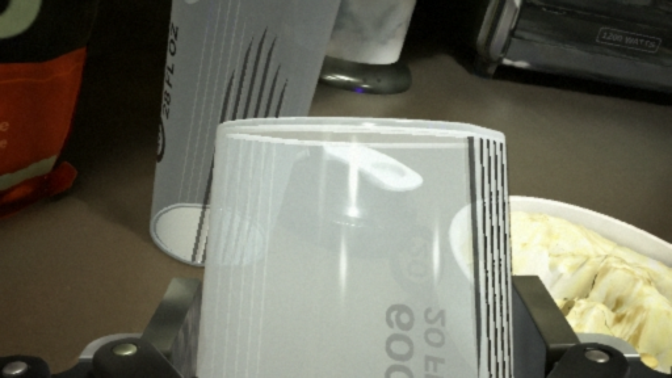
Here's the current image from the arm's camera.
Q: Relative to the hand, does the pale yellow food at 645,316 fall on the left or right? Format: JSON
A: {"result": "right"}
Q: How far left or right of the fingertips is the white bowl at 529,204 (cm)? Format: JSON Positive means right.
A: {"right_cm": 11}
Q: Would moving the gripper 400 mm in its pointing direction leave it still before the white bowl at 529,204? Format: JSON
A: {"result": false}
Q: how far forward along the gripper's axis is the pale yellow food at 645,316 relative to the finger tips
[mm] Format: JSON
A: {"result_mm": 143}
